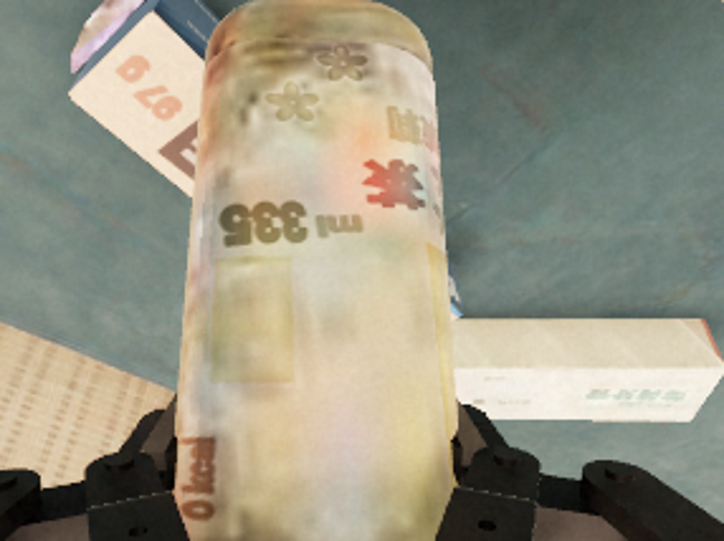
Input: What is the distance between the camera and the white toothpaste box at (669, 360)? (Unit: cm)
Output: 36.9 cm
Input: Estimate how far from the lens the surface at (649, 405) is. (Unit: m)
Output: 0.392 m
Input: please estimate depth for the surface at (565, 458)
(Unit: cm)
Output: 52.4 cm
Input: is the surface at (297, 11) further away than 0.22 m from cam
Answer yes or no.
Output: no
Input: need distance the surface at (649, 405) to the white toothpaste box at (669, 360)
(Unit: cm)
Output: 4.0 cm
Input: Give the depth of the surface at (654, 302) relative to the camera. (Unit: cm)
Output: 38.4 cm
